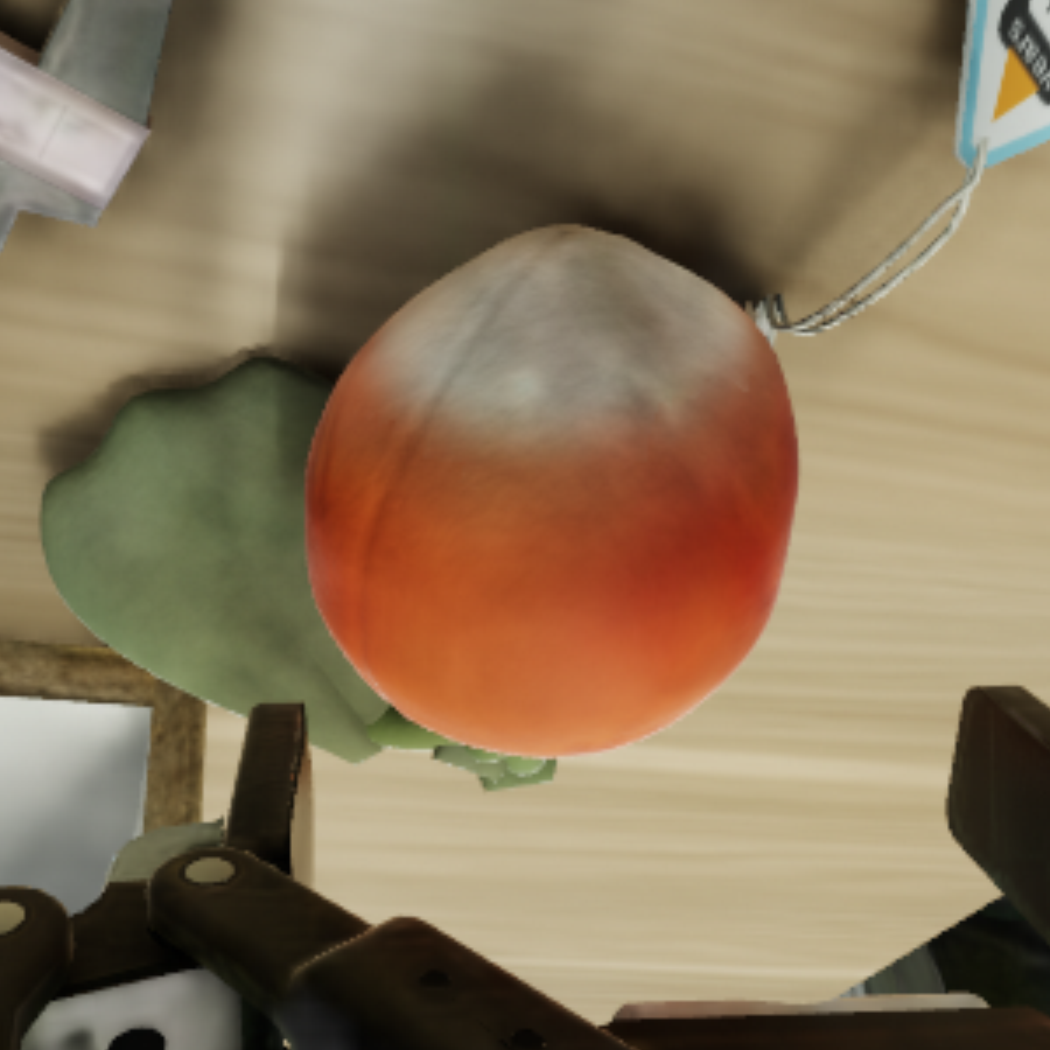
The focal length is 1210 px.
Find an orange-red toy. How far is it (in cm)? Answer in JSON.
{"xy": [537, 568], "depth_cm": 15.2}
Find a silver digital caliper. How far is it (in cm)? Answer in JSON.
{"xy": [68, 166], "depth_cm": 17.0}
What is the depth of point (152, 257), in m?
0.193
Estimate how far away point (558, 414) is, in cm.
15.1
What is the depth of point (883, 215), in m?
0.192
